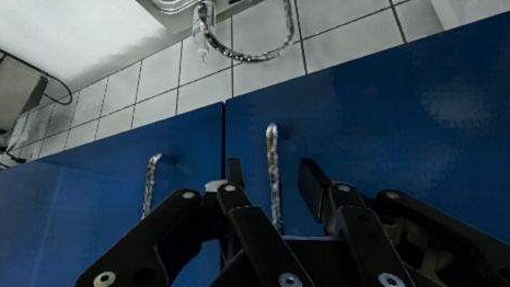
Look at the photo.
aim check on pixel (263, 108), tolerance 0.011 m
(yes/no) No.
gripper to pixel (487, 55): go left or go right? right
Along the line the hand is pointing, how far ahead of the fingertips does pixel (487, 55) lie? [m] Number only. 0.006
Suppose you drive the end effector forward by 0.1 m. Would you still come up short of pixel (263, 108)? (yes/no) No.
